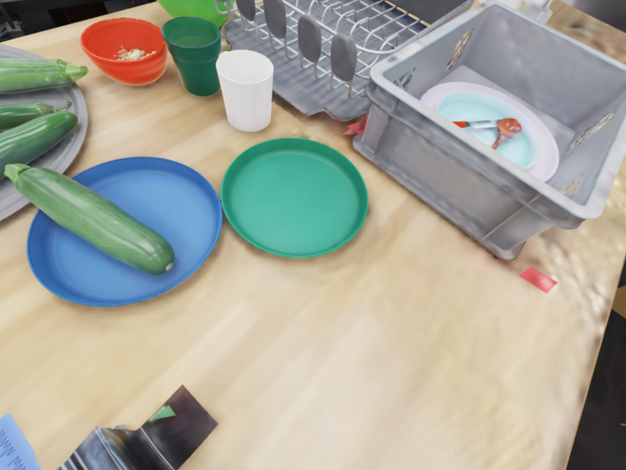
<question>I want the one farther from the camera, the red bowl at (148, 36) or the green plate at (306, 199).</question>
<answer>the red bowl</answer>
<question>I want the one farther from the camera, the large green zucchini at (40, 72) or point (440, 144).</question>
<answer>the large green zucchini at (40, 72)</answer>
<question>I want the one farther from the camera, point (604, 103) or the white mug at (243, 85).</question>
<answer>point (604, 103)</answer>
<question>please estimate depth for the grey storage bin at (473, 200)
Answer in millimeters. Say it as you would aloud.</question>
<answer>three hundred seventy-two millimetres</answer>
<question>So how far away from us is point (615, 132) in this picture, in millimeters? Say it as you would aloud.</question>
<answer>three hundred sixty-nine millimetres</answer>
